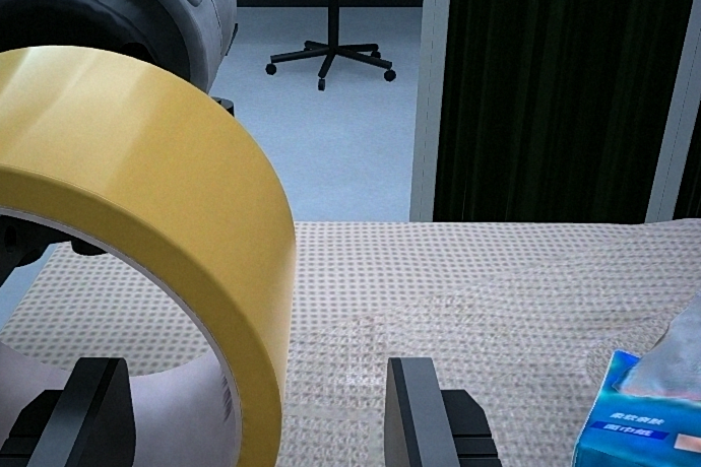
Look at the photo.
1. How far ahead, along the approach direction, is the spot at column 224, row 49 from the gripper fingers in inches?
11.1 in
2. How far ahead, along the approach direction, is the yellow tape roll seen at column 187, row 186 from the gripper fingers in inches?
0.3 in
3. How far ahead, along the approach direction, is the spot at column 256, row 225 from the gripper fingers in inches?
0.6 in
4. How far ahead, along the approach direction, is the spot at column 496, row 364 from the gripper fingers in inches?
13.2 in
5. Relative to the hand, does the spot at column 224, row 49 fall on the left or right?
Left
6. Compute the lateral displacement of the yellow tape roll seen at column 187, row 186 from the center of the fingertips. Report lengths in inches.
0.4 in to the left
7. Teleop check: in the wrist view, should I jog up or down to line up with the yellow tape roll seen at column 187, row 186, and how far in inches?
1.5 in up
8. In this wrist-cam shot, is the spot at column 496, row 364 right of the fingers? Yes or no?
Yes
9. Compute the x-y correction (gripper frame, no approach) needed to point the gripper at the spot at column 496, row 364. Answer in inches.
5.4 in to the right and 9.5 in down
